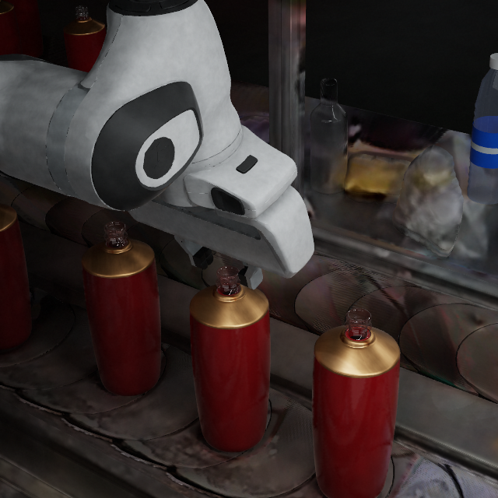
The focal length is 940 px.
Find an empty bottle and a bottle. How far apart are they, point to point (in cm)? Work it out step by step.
Empty bottle: at (331, 133), depth ≈ 147.1 cm
Bottle: at (216, 334), depth ≈ 89.9 cm
Difference across the image ≈ 30.9 cm
Depth difference = 147.1 - 89.9 = 57.2 cm
Distance = √(difference across the image² + depth difference²) = √(30.9² + 57.2²) = 65.0 cm
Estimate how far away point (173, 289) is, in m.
1.242
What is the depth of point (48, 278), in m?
1.273
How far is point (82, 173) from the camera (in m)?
0.672
